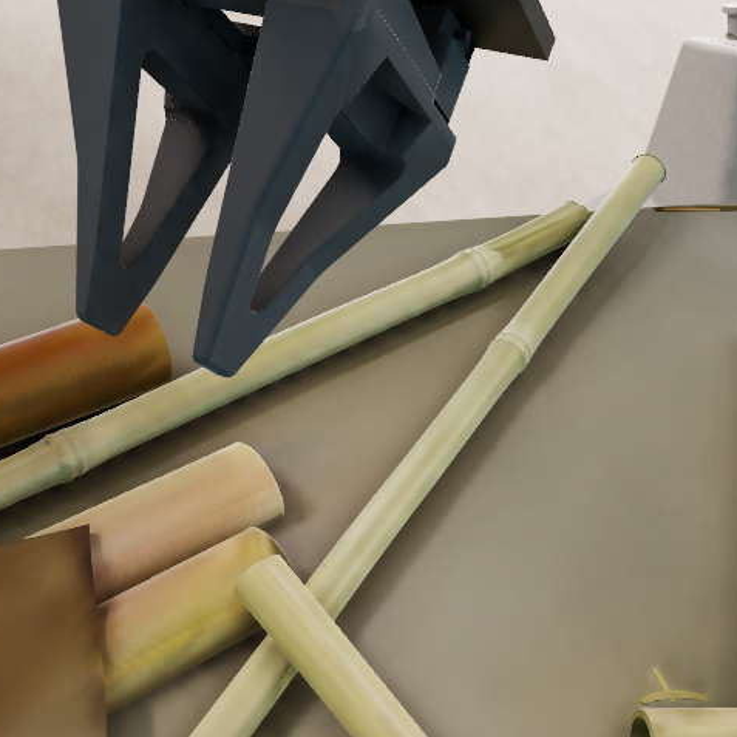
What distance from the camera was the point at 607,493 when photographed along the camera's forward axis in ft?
1.594

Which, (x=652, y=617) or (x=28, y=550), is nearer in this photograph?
(x=28, y=550)

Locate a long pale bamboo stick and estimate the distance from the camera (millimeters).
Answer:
[382, 527], 443 millimeters

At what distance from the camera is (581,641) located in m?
0.436

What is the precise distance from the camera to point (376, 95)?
0.278 m

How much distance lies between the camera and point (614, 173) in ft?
6.794

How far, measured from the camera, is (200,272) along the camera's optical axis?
1.788 feet

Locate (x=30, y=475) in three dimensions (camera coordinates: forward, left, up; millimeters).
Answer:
(437, 116, -37)

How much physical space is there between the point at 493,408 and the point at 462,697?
5.24 inches

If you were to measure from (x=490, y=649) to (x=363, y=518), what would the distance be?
62 millimetres

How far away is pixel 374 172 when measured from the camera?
29.3 centimetres

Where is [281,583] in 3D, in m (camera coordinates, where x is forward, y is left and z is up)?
(0.398, 0.027, -0.067)

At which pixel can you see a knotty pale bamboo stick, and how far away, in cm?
(464, 274), 54.4 cm

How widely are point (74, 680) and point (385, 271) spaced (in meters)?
0.246

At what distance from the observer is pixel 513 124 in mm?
2135

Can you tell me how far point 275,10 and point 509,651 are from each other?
252 millimetres

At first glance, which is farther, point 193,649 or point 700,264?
point 700,264

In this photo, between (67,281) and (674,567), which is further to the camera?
(67,281)

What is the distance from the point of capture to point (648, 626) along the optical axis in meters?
0.445
